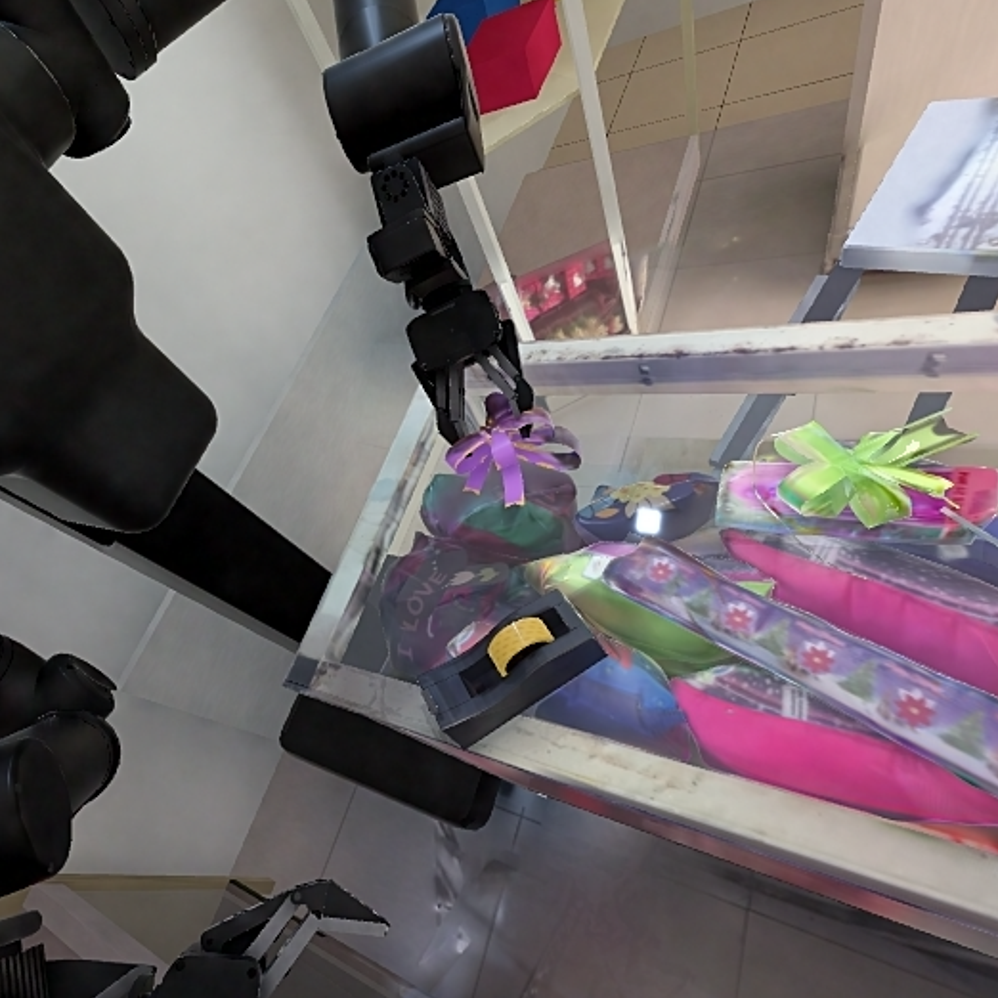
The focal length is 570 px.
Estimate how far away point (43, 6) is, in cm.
44.0
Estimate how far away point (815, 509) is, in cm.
42.1
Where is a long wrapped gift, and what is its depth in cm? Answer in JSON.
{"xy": [786, 645], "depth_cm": 39.8}
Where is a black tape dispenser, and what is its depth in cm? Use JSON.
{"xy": [486, 698], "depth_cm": 43.9}
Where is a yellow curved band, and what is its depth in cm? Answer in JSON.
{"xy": [524, 631], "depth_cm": 42.6}
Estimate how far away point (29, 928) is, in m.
0.310
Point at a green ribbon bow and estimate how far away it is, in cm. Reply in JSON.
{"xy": [876, 463], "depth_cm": 39.2}
